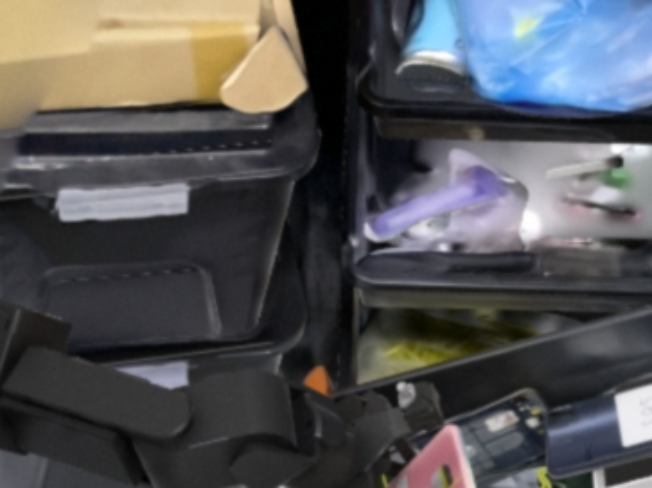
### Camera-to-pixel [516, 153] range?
3.67 metres

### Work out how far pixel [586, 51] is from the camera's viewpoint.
3.42 metres

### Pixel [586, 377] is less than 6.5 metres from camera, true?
yep

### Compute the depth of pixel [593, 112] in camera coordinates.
3.42 metres

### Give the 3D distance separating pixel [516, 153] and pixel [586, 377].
0.23 metres

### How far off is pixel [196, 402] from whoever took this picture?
3.17 metres

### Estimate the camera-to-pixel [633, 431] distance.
3.49 metres

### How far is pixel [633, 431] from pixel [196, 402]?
0.46 metres

